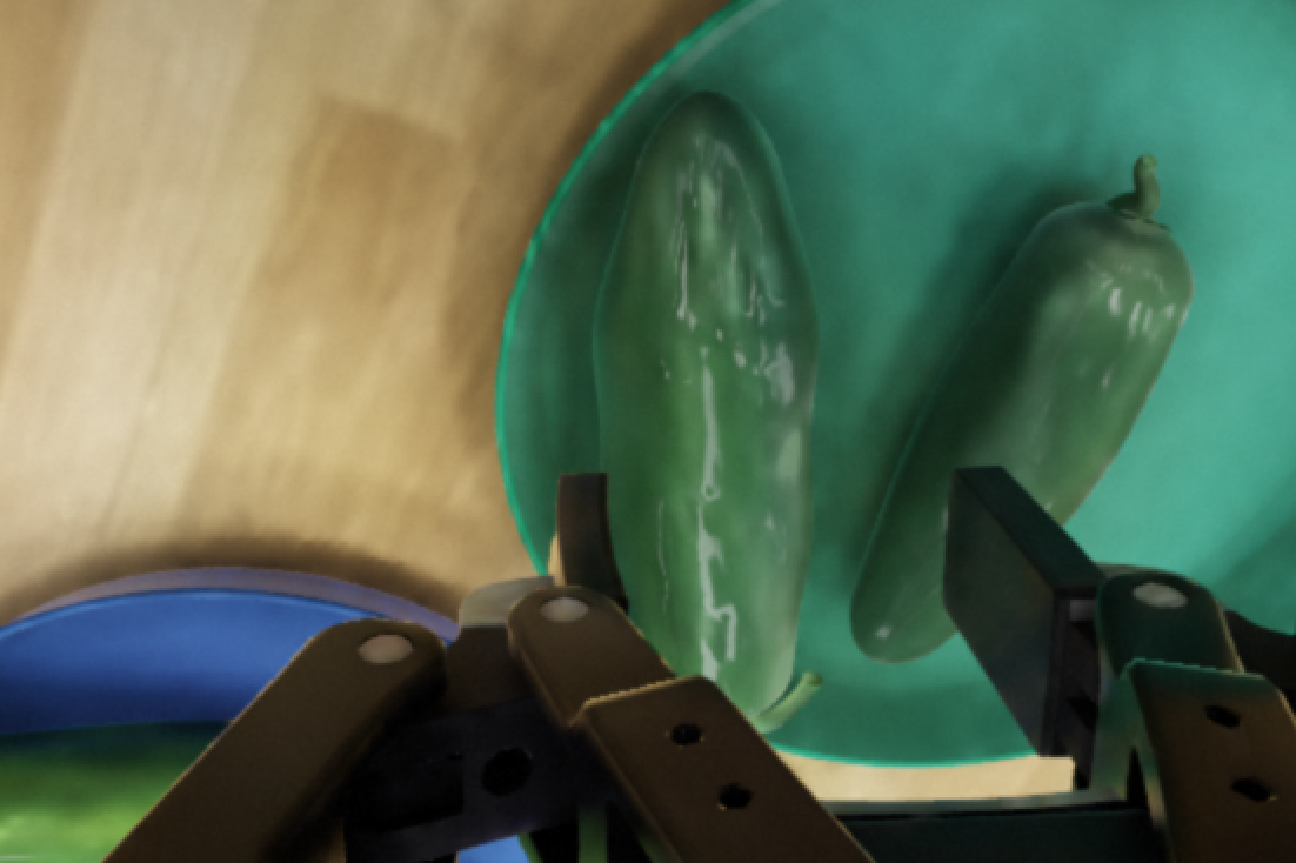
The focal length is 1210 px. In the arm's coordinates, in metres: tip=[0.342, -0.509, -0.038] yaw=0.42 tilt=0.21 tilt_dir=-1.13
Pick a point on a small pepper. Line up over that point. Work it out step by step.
Small pepper: pixel (1029, 391)
Going straight down, the gripper lands at: (733, 399)
Error right in the picture ≈ 0.053 m
Error up in the picture ≈ -0.004 m
Picture right, in the arm's axes = (cos(yaw), sin(yaw)) = (cos(0.42), sin(0.42)) = (0.913, 0.408)
Picture up, in the arm's axes = (-sin(yaw), cos(yaw)) = (-0.408, 0.913)
Move = error right × picture right + error up × picture up = 0.053 × (0.913, 0.408) + (-0.004) × (-0.408, 0.913) = (0.050, 0.018) m
New position = tip + move = (0.342, -0.509) + (0.050, 0.018) = (0.392, -0.491) m
Length of the move = √(0.050² + 0.018²) = 0.053 m
Lined up before the move (within 0.02 m)? 0.053 ≥ 0.02, so no
